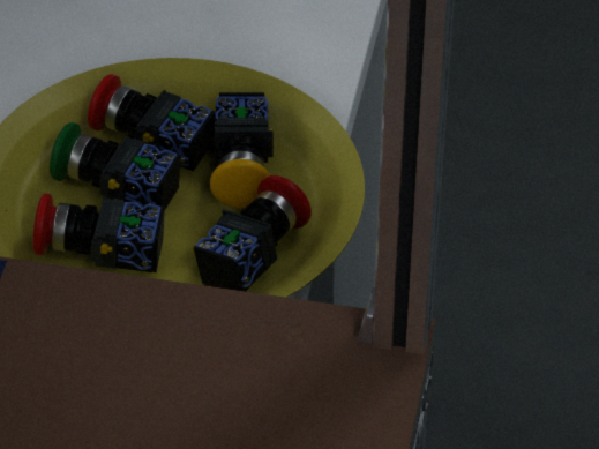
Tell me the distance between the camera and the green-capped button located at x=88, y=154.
1.50 m
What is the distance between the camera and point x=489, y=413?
2.30 m
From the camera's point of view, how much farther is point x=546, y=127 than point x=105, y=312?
1.27 m
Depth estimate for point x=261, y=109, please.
1.53 m
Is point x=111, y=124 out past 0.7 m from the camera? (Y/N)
Y
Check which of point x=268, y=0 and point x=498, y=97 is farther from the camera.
point x=498, y=97
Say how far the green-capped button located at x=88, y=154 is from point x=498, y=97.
1.20 m
